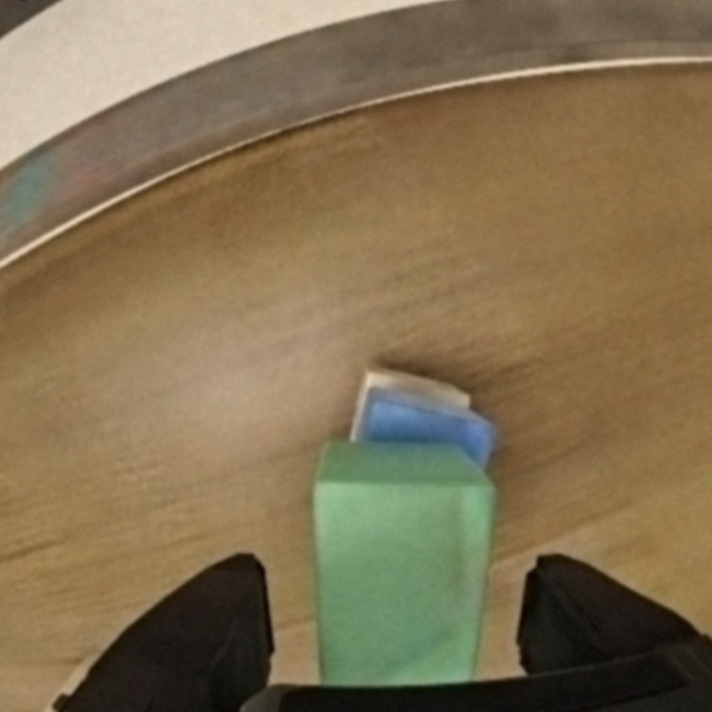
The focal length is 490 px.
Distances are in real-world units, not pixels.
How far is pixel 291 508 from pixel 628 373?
132 mm

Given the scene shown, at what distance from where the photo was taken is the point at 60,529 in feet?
0.533

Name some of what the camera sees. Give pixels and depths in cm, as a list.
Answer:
- green block (397, 527): 7.3 cm
- blue block (409, 415): 10.2 cm

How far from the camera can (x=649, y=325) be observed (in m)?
0.159

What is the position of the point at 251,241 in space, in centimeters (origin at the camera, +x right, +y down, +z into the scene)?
(-3.5, -3.9, 15.8)

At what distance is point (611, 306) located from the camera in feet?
0.521

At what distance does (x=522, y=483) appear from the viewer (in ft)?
0.531

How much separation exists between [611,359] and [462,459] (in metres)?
0.104

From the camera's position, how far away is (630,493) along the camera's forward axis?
16.2 centimetres

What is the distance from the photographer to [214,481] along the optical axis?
16.1 centimetres

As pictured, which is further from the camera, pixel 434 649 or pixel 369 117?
pixel 369 117

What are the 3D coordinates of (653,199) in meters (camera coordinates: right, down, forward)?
(0.114, -0.062, 0.157)

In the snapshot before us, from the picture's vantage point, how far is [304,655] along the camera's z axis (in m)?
0.165

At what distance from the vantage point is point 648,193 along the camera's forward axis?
6.17 inches

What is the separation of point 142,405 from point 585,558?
0.177 meters

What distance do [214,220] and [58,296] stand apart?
0.067 m

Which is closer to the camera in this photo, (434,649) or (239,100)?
(434,649)
